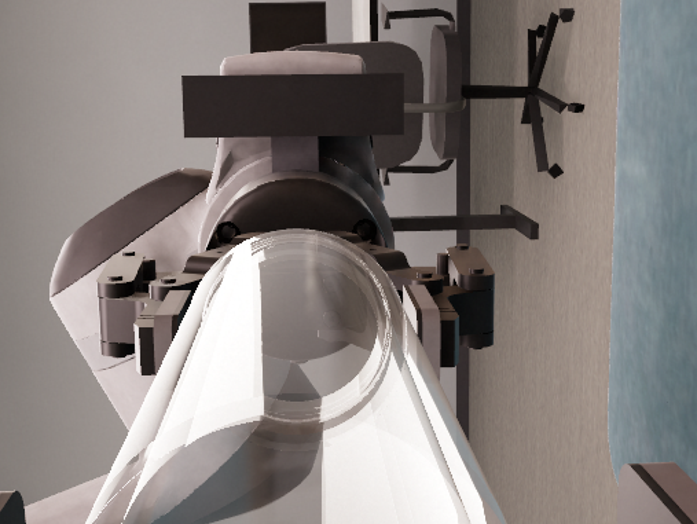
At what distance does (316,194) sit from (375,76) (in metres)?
0.057

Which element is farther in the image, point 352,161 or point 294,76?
point 352,161

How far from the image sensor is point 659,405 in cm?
77.0

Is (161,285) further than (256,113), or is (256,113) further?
(256,113)

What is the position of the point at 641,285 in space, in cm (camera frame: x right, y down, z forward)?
(23.6, 1.9, 80.3)

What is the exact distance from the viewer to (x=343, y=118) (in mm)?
408

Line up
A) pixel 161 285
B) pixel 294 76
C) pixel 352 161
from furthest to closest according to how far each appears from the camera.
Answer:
pixel 352 161 → pixel 294 76 → pixel 161 285

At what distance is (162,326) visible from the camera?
0.899ft

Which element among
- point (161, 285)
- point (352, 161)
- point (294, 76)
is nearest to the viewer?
point (161, 285)

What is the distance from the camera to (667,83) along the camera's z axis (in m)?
0.735

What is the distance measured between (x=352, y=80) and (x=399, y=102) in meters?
0.021

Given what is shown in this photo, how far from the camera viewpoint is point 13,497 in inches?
5.33

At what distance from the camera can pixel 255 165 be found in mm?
435

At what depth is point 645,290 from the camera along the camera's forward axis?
0.794 meters

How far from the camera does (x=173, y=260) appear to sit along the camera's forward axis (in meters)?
0.499

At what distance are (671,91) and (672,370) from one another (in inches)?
8.08

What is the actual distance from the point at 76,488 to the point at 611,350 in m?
0.513

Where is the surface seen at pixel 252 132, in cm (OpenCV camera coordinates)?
(-3.9, -5.3, 40.7)

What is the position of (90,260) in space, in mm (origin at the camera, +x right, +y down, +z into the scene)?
(-129, -1, 497)

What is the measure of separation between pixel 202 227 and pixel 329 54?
0.094m

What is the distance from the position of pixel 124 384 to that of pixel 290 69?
0.188 metres

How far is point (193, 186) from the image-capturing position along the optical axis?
506mm
